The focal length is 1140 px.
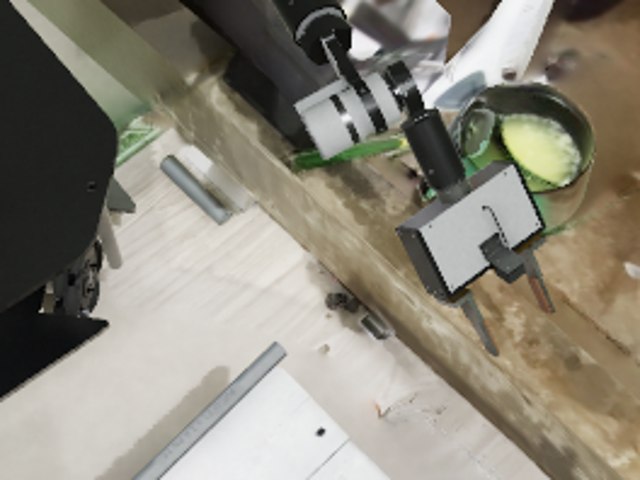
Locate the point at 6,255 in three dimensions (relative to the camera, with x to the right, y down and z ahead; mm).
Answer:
(-352, 17, 1291)

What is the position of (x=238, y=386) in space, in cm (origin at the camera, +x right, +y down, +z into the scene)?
(-8.6, 15.7, 123.0)

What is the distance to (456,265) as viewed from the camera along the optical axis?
1173 mm

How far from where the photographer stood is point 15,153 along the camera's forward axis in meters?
1.358

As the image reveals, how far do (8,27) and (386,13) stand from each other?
487 mm

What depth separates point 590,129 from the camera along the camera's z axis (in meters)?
1.508

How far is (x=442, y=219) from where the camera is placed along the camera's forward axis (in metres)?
1.160

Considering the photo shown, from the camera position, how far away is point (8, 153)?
1358 mm

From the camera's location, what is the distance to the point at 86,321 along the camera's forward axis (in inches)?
57.40

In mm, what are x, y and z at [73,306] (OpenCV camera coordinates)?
(-318, 86, 1493)

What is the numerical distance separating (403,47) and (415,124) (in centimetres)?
35.4

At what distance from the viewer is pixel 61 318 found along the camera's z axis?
146.0cm

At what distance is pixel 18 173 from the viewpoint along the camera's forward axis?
1.345 m

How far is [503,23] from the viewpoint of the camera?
1.642 metres
